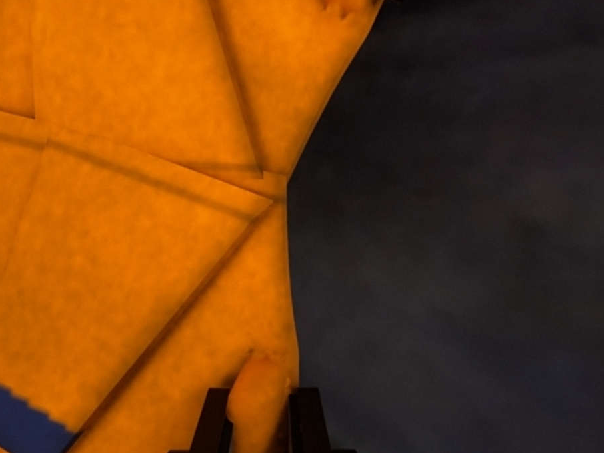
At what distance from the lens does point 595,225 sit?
320mm

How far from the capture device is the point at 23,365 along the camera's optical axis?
0.073m

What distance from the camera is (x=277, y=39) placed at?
0.080 meters

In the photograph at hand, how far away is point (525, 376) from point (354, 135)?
1.199ft

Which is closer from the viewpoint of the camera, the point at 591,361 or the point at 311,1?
the point at 311,1

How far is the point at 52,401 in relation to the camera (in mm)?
74

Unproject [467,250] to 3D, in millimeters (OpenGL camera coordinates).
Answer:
(170, -25, -364)

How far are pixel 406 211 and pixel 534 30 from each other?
0.922 ft

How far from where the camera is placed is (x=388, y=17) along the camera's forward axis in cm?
60.2

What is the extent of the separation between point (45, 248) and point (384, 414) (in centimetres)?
34.9

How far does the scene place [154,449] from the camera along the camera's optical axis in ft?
0.265

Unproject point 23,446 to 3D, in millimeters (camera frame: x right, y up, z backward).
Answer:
(-67, -52, -74)

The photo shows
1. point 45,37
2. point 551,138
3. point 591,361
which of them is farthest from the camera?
point 551,138

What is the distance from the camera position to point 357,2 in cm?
7.5

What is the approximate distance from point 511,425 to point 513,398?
2.1cm

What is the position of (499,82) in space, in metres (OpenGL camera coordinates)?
(0.239, 0.178, -0.427)

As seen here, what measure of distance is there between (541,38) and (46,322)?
56.3 centimetres

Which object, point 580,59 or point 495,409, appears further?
point 580,59

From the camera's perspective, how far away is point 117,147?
0.074 metres

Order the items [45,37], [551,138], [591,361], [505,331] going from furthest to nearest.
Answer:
[551,138], [505,331], [591,361], [45,37]

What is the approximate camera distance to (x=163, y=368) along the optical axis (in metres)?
0.080

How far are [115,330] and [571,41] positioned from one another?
542 mm

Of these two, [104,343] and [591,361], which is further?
[591,361]
